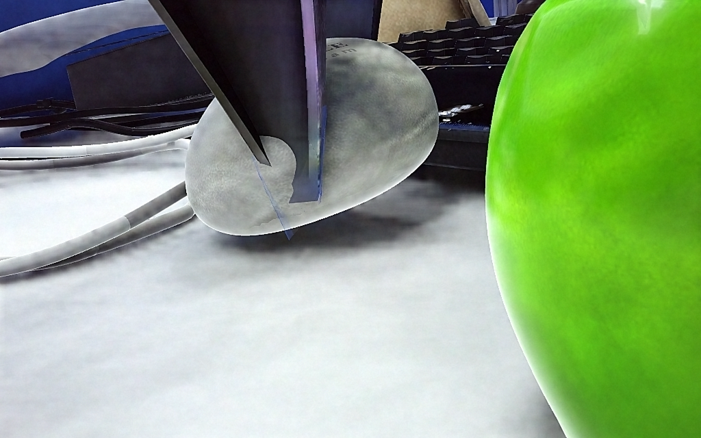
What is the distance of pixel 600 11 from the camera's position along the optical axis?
10.8 centimetres

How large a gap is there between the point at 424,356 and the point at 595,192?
0.094 metres

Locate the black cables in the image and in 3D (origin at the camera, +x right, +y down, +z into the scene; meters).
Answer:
(61, 116), at (-0.158, -0.056, 0.550)

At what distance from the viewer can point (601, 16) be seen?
107mm

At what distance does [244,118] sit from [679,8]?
169mm

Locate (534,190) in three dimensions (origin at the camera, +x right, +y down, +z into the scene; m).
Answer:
(0.020, -0.003, 0.110)

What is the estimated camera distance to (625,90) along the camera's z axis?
10.0cm

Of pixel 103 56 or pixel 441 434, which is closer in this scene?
pixel 441 434

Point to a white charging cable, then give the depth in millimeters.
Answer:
[43,258], 269 millimeters

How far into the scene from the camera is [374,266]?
0.827 feet

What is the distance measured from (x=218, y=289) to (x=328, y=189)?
4.1 cm

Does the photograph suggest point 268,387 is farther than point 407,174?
No

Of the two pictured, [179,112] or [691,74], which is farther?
[179,112]

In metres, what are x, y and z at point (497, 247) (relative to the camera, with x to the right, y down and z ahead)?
(0.018, 0.003, 0.121)

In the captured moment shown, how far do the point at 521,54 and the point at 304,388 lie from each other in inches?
3.30

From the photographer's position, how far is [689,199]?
0.095 meters

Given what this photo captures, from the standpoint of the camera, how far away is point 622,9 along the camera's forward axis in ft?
0.343

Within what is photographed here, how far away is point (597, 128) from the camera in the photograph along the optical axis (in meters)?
0.102

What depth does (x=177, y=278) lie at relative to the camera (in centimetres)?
25.7
